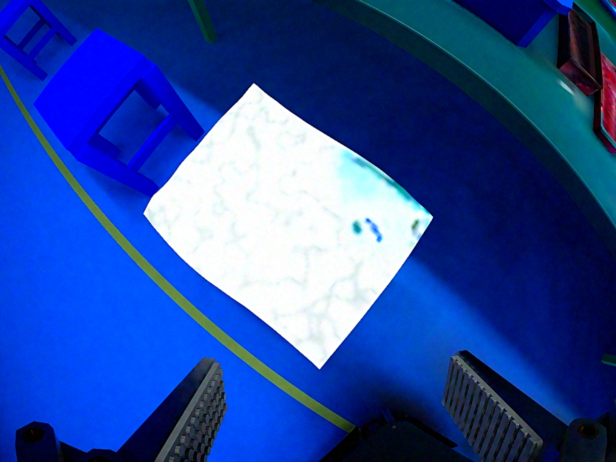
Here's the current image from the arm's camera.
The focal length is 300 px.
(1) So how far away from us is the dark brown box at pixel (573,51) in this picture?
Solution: 240 millimeters
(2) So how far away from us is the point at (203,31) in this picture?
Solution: 1077 millimeters
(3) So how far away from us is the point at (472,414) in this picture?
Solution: 73 millimeters
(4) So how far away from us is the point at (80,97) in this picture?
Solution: 589 millimeters
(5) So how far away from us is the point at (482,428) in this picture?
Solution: 65 millimeters
